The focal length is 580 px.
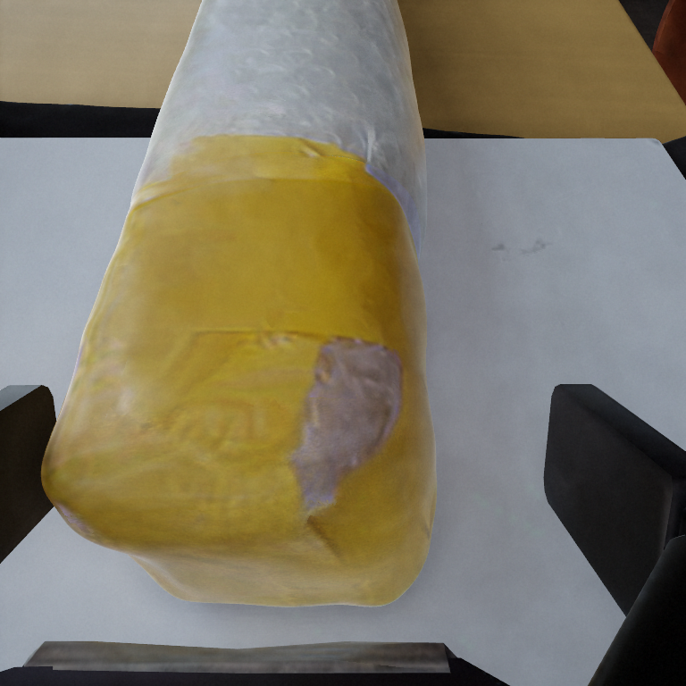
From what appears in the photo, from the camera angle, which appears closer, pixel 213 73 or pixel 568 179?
pixel 213 73

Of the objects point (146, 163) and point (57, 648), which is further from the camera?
point (146, 163)

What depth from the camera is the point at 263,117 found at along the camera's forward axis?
12.8 cm

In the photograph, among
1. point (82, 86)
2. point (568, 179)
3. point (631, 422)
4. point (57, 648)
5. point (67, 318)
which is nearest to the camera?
point (57, 648)

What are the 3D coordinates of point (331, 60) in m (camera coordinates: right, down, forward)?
(-0.003, -0.071, 0.145)

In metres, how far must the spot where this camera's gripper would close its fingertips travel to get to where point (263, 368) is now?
0.029

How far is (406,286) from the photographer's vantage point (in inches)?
4.43

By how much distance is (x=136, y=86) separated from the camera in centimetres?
29.3

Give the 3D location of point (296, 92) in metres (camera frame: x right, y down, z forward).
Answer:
(-0.011, -0.058, 0.134)

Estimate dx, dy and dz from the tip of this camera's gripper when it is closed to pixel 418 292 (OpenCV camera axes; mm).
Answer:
(23, -24, 5)

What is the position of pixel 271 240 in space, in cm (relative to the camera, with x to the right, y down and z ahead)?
(-1.3, -1.9, 10.5)

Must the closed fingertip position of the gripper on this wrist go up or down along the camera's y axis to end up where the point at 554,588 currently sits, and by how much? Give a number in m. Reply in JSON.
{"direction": "down", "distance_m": 0.041}

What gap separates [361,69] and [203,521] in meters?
0.116

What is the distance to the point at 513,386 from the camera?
16.2 cm

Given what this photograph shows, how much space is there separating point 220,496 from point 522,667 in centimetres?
8.2

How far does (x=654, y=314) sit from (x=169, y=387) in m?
0.155

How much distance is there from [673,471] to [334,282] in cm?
5.8

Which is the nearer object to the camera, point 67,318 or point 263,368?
point 263,368

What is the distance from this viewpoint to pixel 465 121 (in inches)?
11.14

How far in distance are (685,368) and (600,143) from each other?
0.372 ft

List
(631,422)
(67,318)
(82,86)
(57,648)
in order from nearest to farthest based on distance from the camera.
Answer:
(57,648), (631,422), (67,318), (82,86)

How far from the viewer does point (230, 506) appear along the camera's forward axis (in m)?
0.080

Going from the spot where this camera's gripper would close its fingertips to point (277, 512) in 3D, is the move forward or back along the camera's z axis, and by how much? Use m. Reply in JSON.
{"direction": "back", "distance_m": 0.034}

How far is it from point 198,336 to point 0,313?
113 mm

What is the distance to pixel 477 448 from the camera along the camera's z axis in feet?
0.491

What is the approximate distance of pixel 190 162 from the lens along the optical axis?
0.407 feet

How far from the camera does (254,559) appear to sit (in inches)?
3.50
